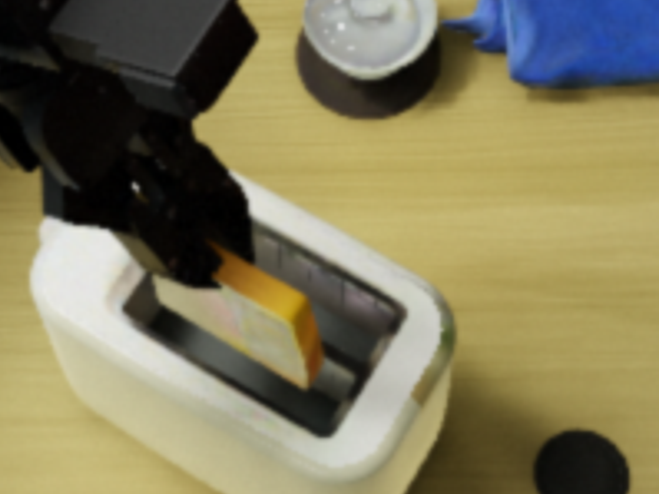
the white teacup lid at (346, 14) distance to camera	1.099 meters.
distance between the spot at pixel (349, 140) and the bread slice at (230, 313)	0.328 meters.
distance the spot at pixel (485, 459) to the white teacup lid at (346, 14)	0.296 meters.
